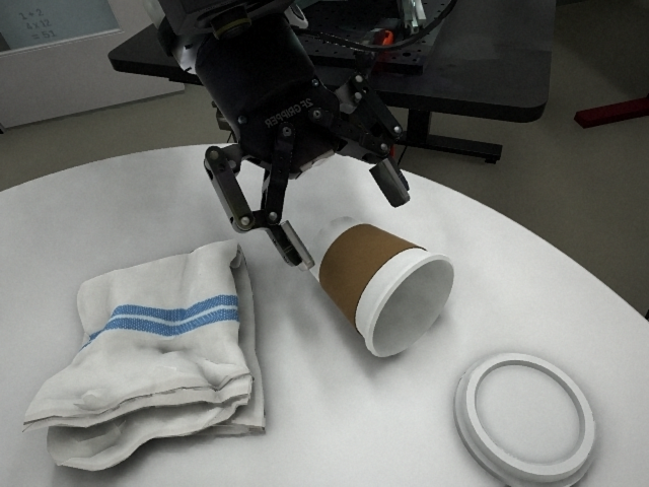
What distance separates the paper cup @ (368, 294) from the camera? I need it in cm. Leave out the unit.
27.8
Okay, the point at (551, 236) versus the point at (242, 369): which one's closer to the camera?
point at (242, 369)
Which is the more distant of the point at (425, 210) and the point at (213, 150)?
point at (425, 210)
